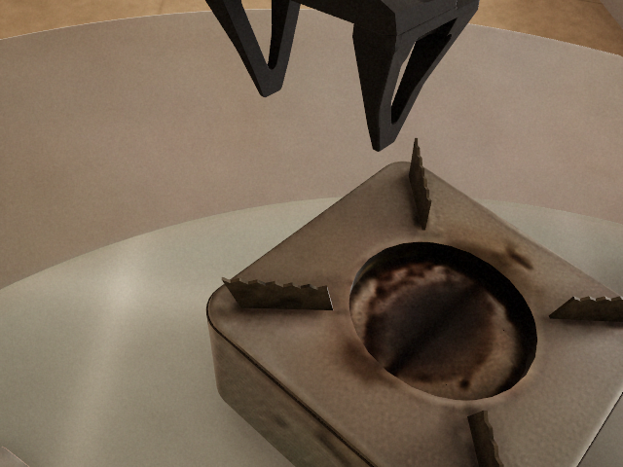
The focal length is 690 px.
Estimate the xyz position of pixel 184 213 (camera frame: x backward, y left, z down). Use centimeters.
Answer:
(-48.4, 8.9, -1.4)

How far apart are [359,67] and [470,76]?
405 mm

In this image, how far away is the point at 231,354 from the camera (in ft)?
1.05

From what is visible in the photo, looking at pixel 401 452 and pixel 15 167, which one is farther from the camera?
pixel 15 167

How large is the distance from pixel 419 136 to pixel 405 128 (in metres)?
0.01

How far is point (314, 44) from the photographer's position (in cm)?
66.0

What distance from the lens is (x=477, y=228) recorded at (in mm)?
387

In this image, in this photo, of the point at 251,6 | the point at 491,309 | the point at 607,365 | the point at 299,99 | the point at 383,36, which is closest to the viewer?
the point at 383,36

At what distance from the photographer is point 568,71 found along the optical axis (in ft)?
2.30

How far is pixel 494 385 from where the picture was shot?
0.33m

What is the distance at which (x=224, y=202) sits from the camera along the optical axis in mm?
498

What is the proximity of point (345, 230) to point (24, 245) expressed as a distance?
0.706ft

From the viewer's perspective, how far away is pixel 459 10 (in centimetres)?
29.3

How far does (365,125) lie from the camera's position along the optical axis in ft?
1.92

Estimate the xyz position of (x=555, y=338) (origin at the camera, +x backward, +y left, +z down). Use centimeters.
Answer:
(-34.2, -12.1, 5.2)

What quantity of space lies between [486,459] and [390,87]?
0.16 metres

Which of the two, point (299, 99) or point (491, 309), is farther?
point (299, 99)

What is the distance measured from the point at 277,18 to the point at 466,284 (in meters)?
0.17

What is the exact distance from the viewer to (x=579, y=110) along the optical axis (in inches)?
25.76

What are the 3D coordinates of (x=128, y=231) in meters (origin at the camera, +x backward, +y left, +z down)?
(-0.465, 0.123, -0.002)

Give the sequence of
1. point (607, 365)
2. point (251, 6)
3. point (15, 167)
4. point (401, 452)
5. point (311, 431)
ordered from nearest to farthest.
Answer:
point (401, 452) → point (311, 431) → point (607, 365) → point (15, 167) → point (251, 6)

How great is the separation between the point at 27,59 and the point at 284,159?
0.23 m
